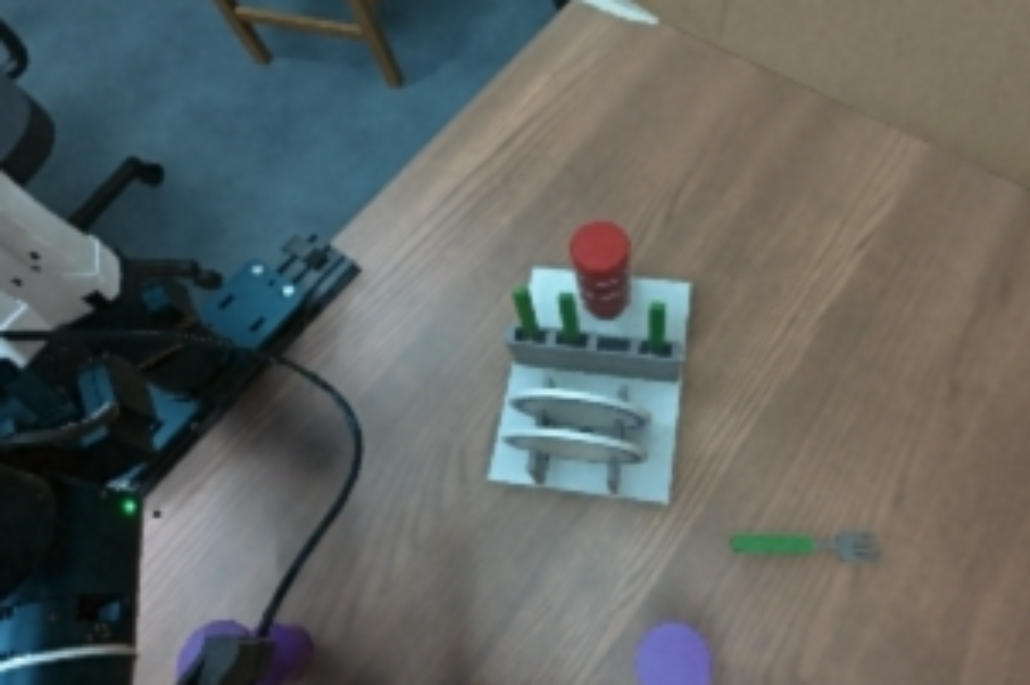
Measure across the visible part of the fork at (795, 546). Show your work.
Physical span ≈ 9.4 cm
Opposite edges: (730, 546), (852, 546)
Apparent span = 852 - 730 = 122 px
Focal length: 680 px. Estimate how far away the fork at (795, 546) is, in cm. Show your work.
Distance from the camera = focal length × physical span / apparent span = 680 × 9.4 / 122 = 52.4 cm
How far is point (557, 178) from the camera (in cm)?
68.7
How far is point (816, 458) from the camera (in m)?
0.556
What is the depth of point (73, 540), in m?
0.289
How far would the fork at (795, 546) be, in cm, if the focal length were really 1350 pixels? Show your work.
Distance from the camera = focal length × physical span / apparent span = 1350 × 9.4 / 122 = 104.0 cm
